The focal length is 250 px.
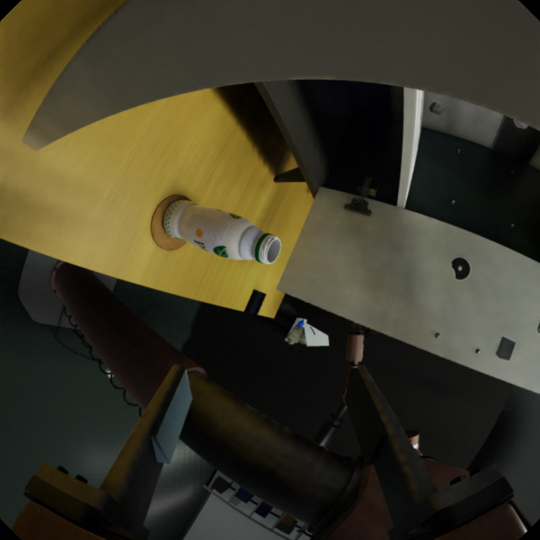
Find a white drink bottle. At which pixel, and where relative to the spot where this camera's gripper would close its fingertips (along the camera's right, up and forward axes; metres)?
(178,219), offset (-0.142, 0.135, 0.259)

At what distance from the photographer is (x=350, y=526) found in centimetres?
21.3

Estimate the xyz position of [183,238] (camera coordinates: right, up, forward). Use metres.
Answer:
(-0.135, 0.050, 0.379)

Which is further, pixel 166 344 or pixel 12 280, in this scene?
pixel 12 280

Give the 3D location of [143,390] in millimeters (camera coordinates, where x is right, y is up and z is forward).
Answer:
(-269, -257, 450)

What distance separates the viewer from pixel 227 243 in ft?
1.07

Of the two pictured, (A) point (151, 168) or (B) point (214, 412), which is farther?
(B) point (214, 412)

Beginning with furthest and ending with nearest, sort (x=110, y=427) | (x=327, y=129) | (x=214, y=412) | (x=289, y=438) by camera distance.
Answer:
(x=110, y=427)
(x=327, y=129)
(x=214, y=412)
(x=289, y=438)

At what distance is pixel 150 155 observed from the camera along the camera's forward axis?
0.33 meters

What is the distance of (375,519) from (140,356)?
54.8 cm

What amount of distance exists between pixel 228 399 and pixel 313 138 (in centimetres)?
55.7

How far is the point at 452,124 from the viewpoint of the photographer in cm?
44.9

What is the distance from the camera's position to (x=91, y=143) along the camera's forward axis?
0.24 meters

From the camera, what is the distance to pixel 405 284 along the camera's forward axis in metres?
0.44

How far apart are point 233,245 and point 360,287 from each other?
0.904 feet

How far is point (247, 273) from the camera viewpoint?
686mm

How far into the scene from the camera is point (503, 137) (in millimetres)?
367

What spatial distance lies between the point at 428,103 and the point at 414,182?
0.718 feet
